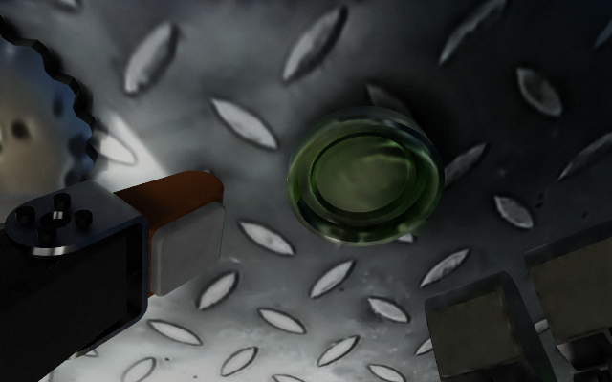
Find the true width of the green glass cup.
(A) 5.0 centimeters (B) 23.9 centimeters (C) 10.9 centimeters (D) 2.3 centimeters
(A) 5.0 centimeters
